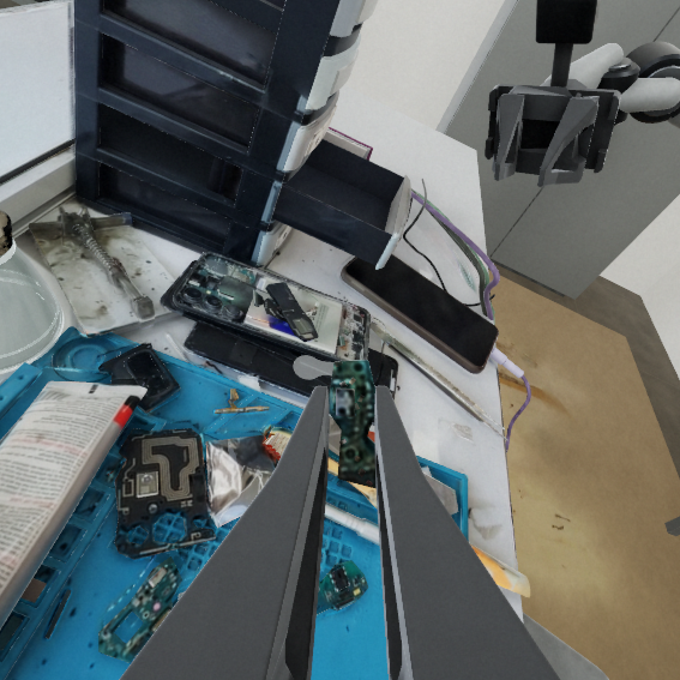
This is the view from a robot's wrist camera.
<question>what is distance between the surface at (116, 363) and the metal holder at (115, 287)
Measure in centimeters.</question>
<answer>6.4</answer>
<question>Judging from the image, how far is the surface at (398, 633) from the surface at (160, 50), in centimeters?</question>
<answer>35.3</answer>
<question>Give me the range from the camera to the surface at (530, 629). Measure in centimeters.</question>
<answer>84.1</answer>
